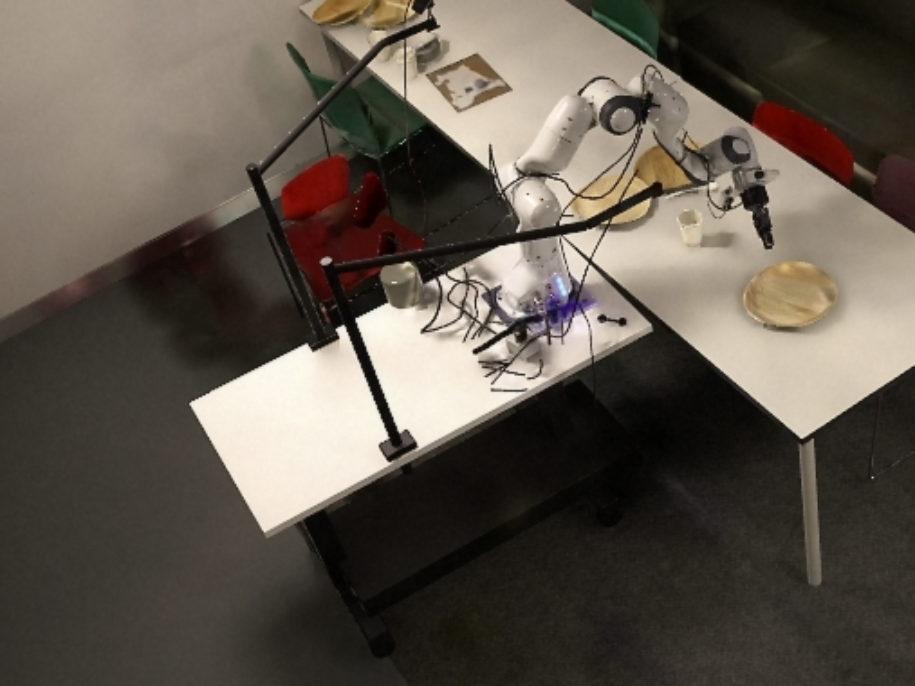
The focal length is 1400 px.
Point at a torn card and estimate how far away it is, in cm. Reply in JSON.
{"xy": [471, 85], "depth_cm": 488.2}
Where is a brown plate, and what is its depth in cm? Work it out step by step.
Position in the image: (800, 302)
Opposite edges: (743, 294), (839, 294)
Size in pixels = 839 - 743 = 96 px
Real size ≈ 26.4 cm
Depth = focal length · real size / size in pixels = 1400 · 26.4 / 96 = 385.0 cm
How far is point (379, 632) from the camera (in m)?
4.127
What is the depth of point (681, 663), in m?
4.053
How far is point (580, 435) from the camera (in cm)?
441.5
